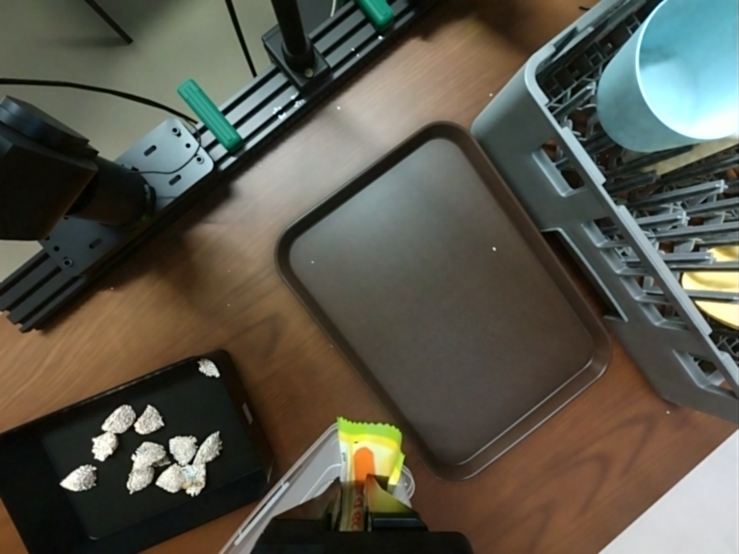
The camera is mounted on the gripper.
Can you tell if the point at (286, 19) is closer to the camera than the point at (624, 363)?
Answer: yes
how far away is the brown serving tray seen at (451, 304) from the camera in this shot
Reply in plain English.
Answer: Roughly 333 millimeters.
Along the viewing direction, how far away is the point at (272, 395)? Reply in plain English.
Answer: It's 328 millimeters away.
